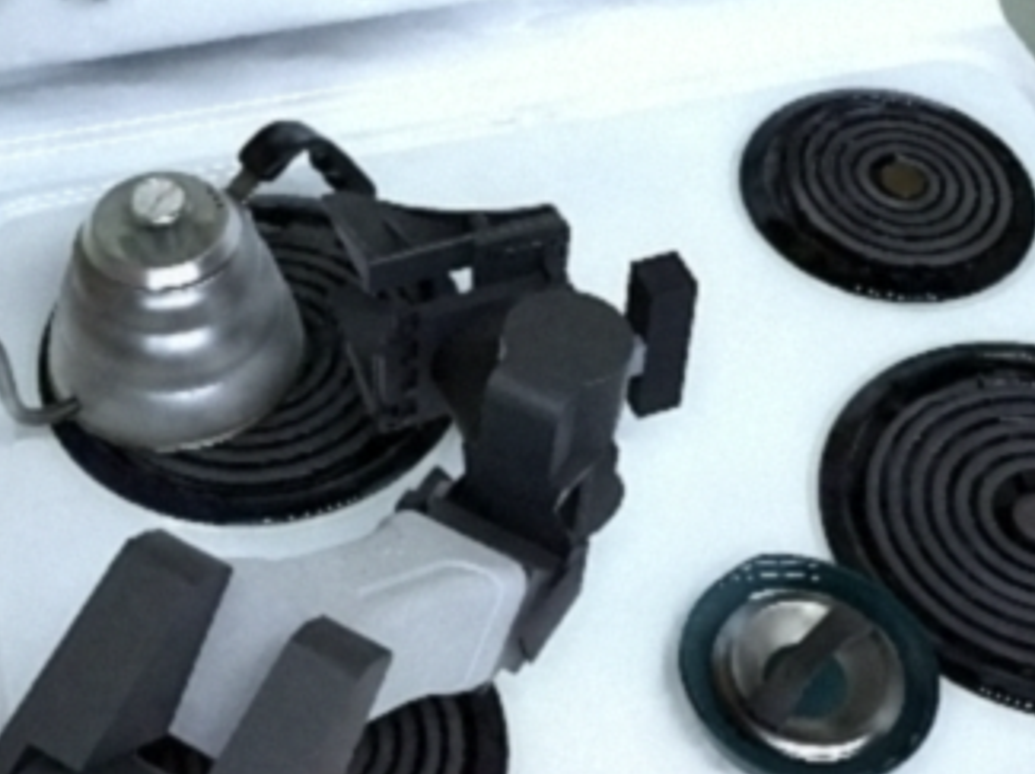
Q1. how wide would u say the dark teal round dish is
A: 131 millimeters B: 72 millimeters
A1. A

